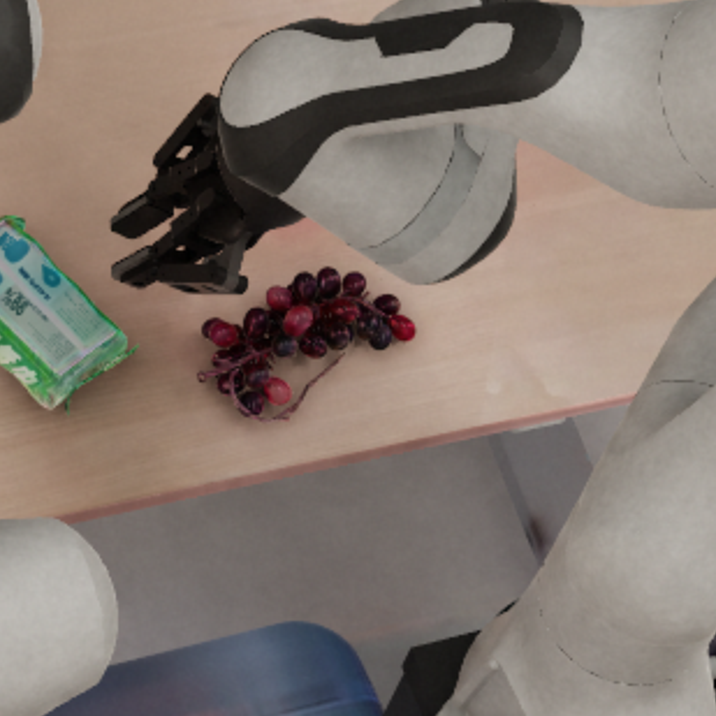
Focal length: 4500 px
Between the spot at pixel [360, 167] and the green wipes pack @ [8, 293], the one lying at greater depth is the green wipes pack @ [8, 293].
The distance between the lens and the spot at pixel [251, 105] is 8 feet.
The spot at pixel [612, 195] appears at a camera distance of 10 feet.
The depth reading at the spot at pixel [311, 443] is 10 feet.
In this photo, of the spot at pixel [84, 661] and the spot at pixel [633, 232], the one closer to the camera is the spot at pixel [84, 661].
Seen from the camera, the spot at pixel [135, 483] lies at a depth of 9 feet.
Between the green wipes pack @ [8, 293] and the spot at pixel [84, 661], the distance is 2 feet.
